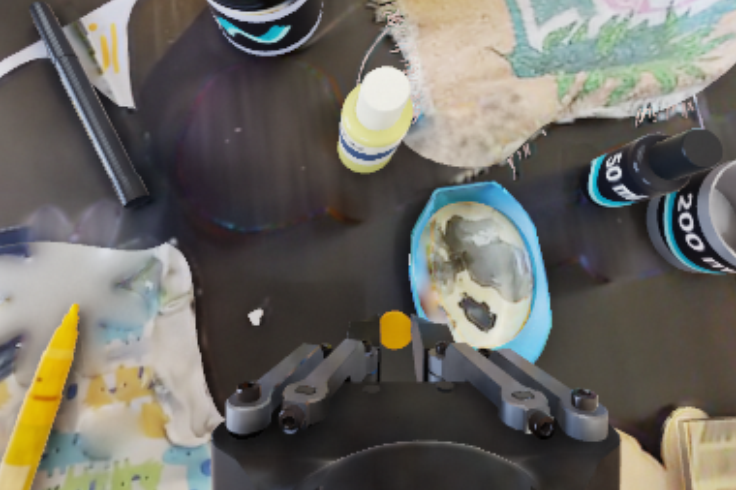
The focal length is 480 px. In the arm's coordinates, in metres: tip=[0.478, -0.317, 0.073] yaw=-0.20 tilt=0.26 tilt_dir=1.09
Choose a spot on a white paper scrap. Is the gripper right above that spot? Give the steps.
White paper scrap: pixel (101, 64)
Going straight down, the gripper lands at: (382, 311)
Gap right in the picture ≈ -0.181 m
Gap up in the picture ≈ 0.147 m
Picture right, in the arm's axes = (cos(yaw), sin(yaw)) = (cos(-0.20), sin(-0.20)) = (0.980, -0.199)
Picture up, in the arm's axes = (-sin(yaw), cos(yaw)) = (0.199, 0.980)
Move = gap right * picture right + gap up * picture up = -0.181 * (0.980, -0.199) + 0.147 * (0.199, 0.980) = (-0.148, 0.180) m
Goal = tip + move = (0.478, -0.317) + (-0.148, 0.180) = (0.330, -0.137) m
Distance to move = sqrt((-0.148)^2 + 0.180^2) = 0.233 m
Lined up (within 0.02 m)? 0.233 >= 0.02, so no
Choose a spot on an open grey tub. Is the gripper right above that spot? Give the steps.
Open grey tub: pixel (690, 221)
Going straight down, the gripper lands at: (382, 311)
Gap right in the picture ≈ 0.169 m
Gap up in the picture ≈ 0.055 m
Picture right, in the arm's axes = (cos(yaw), sin(yaw)) = (cos(-0.20), sin(-0.20)) = (0.980, -0.199)
Picture up, in the arm's axes = (-sin(yaw), cos(yaw)) = (0.199, 0.980)
Move = gap right * picture right + gap up * picture up = 0.169 * (0.980, -0.199) + 0.055 * (0.199, 0.980) = (0.177, 0.020) m
Goal = tip + move = (0.478, -0.317) + (0.177, 0.020) = (0.655, -0.297) m
Distance to move = sqrt(0.177^2 + 0.020^2) = 0.178 m
Lined up (within 0.02 m)? 0.178 >= 0.02, so no
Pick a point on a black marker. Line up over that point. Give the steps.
Black marker: pixel (86, 101)
Going straight down, the gripper lands at: (382, 311)
Gap right in the picture ≈ -0.179 m
Gap up in the picture ≈ 0.118 m
Picture right, in the arm's axes = (cos(yaw), sin(yaw)) = (cos(-0.20), sin(-0.20)) = (0.980, -0.199)
Picture up, in the arm's axes = (-sin(yaw), cos(yaw)) = (0.199, 0.980)
Move = gap right * picture right + gap up * picture up = -0.179 * (0.980, -0.199) + 0.118 * (0.199, 0.980) = (-0.152, 0.151) m
Goal = tip + move = (0.478, -0.317) + (-0.152, 0.151) = (0.326, -0.166) m
Distance to move = sqrt((-0.152)^2 + 0.151^2) = 0.214 m
Lined up before moving (within 0.02 m)? 0.214 >= 0.02, so no
